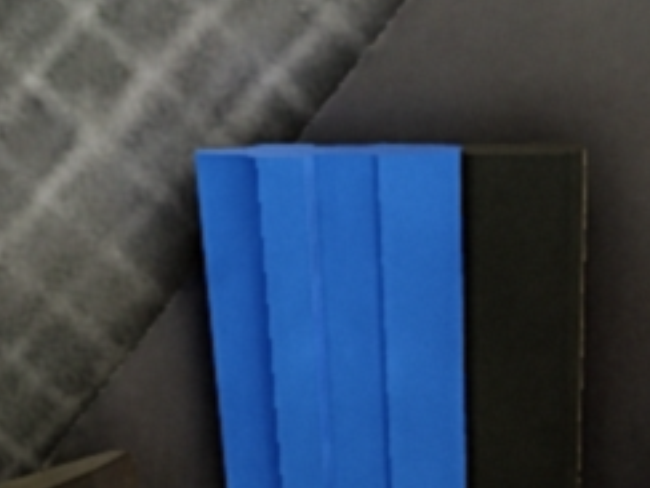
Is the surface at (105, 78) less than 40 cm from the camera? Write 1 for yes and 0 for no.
1

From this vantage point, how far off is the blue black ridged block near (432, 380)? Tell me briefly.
Roughly 15.7 cm.

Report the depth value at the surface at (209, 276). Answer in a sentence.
It's about 15.7 cm away.

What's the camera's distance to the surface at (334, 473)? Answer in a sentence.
I'd estimate 16.2 cm.

